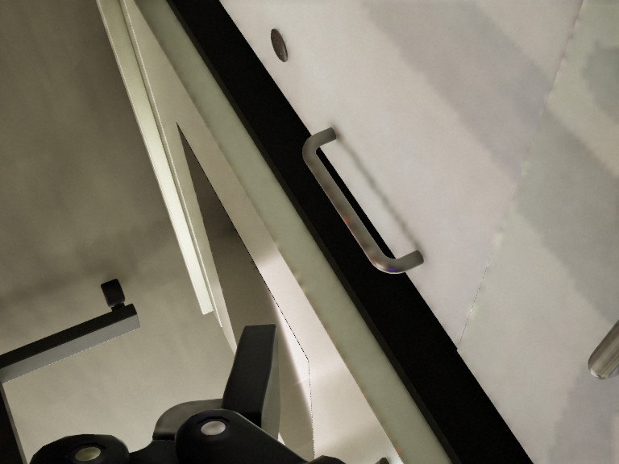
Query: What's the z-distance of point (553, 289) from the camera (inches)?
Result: In this image, the depth of point (553, 289) is roughly 11.2 inches.
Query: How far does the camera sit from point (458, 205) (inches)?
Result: From the viewpoint of this photo, point (458, 205) is 13.2 inches away.
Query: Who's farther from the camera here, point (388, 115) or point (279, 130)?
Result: Between point (388, 115) and point (279, 130), the more distant from the lens is point (279, 130).
